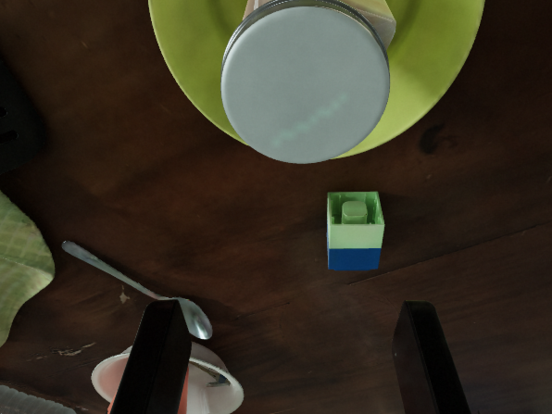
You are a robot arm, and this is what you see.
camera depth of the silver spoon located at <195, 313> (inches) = 13.8
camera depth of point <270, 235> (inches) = 11.6
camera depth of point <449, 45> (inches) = 6.6
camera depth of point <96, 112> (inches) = 9.4
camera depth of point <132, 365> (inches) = 3.3
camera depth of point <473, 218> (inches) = 10.8
